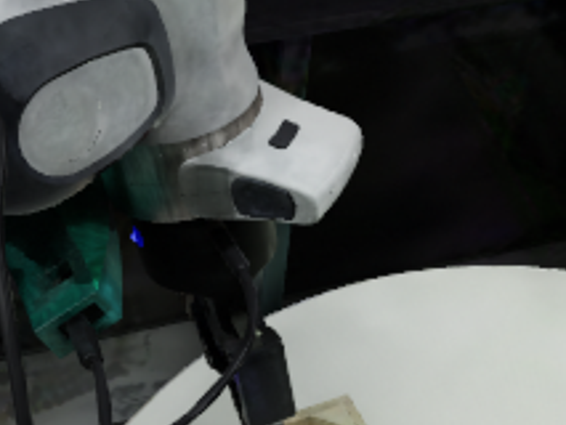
Taking depth into account, the point at 399,359 and the point at 17,144 are 72 cm apart.
From the viewpoint of this photo, the point at 554,386 is 114 cm away.
Of the point at 399,359 and the point at 112,118, the one in front from the camera's view is the point at 112,118.
Comparing the point at 243,107 and the point at 362,296, the smaller distance from the camera belongs to the point at 243,107.
The point at 235,197 has a depth from the camera of 58 cm.
By my estimate, the point at 17,144 is 48 cm from the camera.
